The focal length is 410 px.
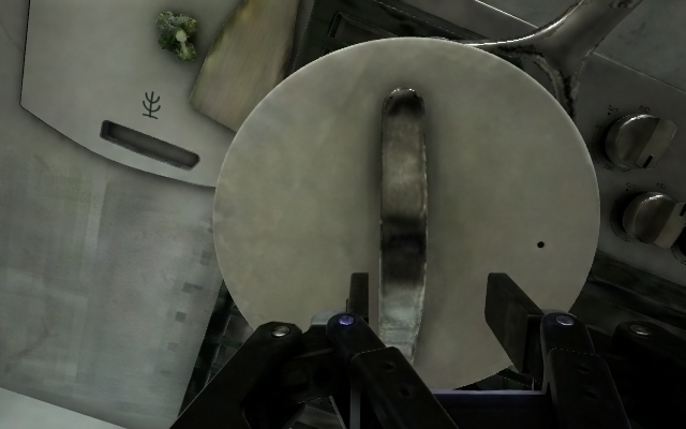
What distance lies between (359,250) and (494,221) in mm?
71

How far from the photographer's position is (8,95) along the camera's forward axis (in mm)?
364

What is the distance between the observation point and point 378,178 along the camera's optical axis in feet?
0.667

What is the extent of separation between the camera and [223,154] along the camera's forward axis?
14.29 inches

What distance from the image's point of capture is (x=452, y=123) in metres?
0.193

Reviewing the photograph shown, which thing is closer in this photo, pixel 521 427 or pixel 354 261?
pixel 521 427

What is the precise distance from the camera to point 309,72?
7.48 inches

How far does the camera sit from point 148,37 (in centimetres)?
33.3

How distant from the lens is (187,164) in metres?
0.378

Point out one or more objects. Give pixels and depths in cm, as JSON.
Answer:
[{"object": "hob grate", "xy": [623, 293], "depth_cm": 34.9}, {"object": "stove knob", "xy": [649, 222], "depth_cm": 33.2}]

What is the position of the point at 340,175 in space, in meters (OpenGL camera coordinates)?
(-0.001, 0.020, -0.204)

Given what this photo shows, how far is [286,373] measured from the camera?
11.5cm

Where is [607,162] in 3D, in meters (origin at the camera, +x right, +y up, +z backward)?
(0.224, 0.044, -0.344)

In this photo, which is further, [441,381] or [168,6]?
[168,6]

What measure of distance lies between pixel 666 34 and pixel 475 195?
261mm

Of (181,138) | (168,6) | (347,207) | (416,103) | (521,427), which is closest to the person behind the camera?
(521,427)

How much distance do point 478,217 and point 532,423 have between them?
132 millimetres

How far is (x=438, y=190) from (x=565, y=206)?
6.3 centimetres
